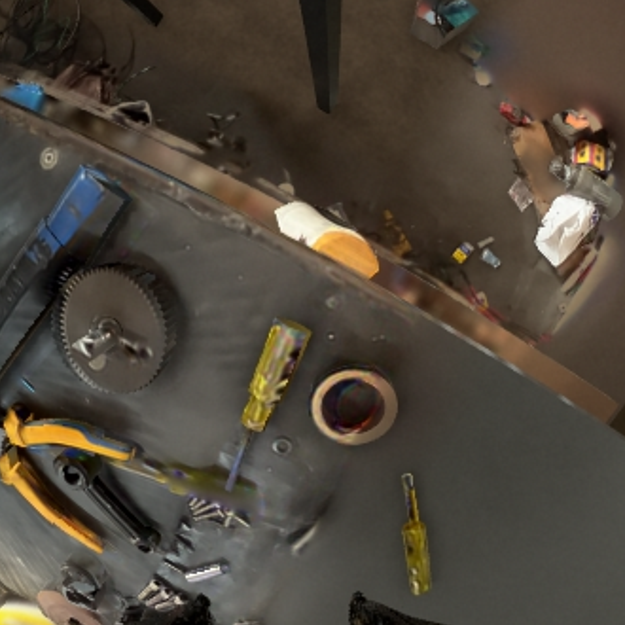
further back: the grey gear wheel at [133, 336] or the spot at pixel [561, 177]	the spot at pixel [561, 177]
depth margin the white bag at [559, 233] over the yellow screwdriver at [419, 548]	902 mm
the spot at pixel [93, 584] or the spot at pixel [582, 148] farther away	the spot at pixel [582, 148]
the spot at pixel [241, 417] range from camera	258 mm
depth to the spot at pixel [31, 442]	258 mm
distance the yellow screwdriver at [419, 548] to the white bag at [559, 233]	1184 mm
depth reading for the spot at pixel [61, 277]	229 mm
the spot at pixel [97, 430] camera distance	263 mm
